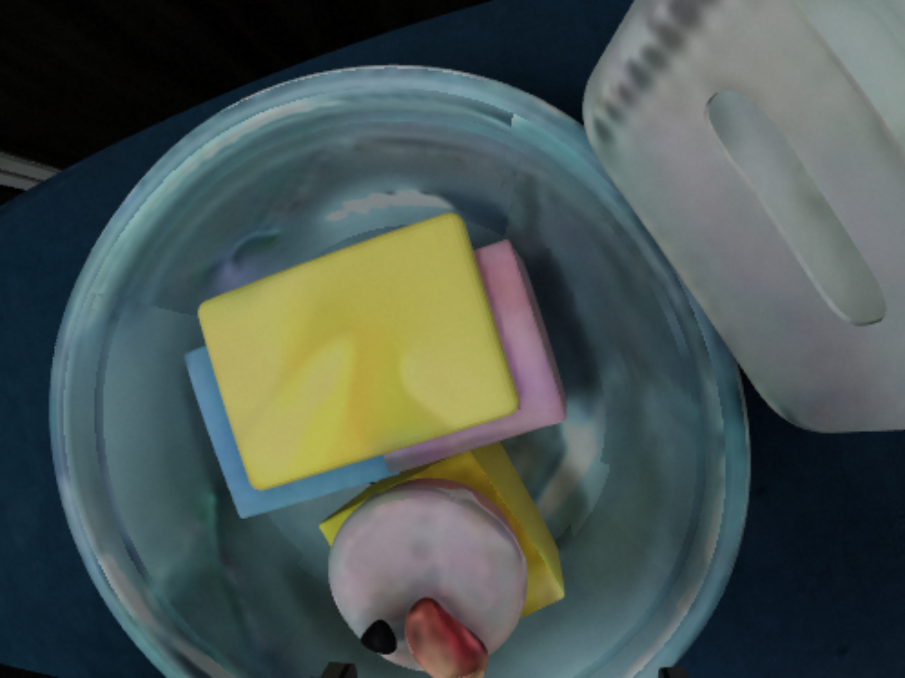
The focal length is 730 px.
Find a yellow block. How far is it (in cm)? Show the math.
Pixel: (356, 339)
Endpoints: (325, 254), (387, 453)
Apparent span = sqrt((387 - 325)^2 + (453 - 254)^2) = 208 px
True span: about 7.3 cm
Distance from the camera = focal length * true span / apparent span = 730 * 7.3 / 208 = 25.6 cm
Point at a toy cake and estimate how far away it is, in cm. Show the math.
Pixel: (428, 570)
Endpoints: (341, 524), (518, 623)
Apparent span = sqrt((518 - 341)^2 + (623 - 524)^2) = 203 px
True span: about 6.8 cm
Distance from the camera = focal length * true span / apparent span = 730 * 6.8 / 203 = 24.5 cm
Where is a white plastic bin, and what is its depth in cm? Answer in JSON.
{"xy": [755, 125], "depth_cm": 24.8}
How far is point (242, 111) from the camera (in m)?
0.222
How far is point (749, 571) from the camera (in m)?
0.335
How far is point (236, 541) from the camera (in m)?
0.305
